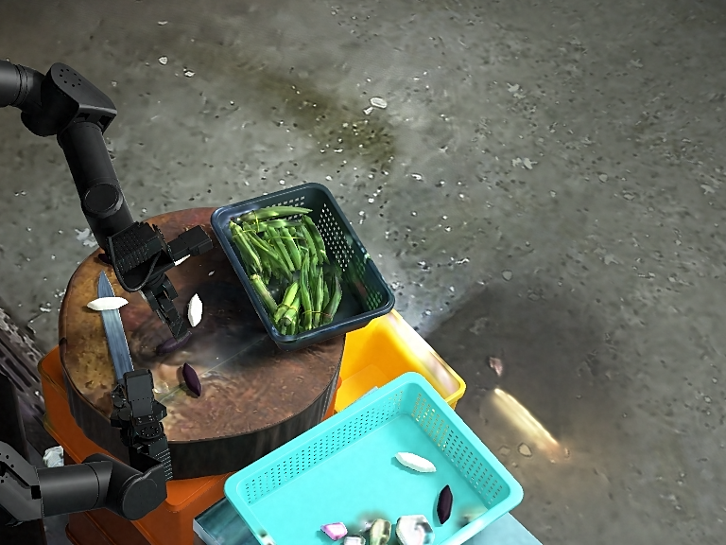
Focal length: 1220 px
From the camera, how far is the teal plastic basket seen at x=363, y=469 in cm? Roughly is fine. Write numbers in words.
Two hundred fifteen centimetres.
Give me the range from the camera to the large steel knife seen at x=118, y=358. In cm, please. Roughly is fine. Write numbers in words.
Two hundred thirty centimetres.
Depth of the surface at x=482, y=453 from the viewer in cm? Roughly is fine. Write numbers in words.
Two hundred eleven centimetres.
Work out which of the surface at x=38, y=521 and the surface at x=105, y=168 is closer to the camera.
The surface at x=105, y=168.
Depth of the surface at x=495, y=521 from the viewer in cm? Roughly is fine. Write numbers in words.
Two hundred twelve centimetres.
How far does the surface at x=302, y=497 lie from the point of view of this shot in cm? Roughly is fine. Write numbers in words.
Two hundred ten centimetres.
